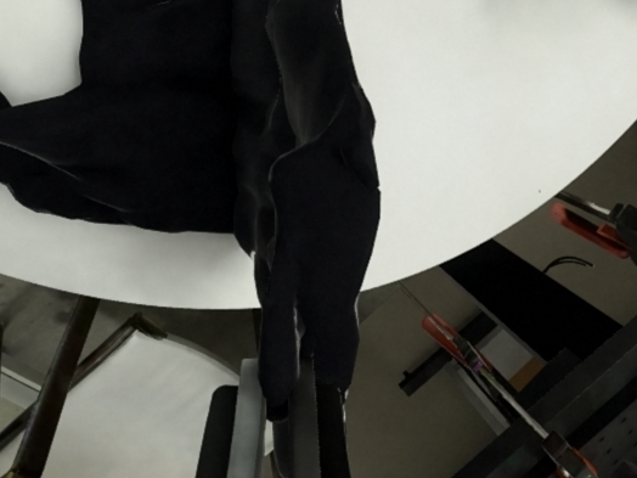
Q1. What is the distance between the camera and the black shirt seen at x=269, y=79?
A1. I'd estimate 7.6 inches.

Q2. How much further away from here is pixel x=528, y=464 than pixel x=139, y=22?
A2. I'd say 8.6 inches.

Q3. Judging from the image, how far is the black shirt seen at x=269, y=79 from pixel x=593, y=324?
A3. Roughly 17.5 inches in a straight line.

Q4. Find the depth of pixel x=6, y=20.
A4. Depth: 8.0 inches.

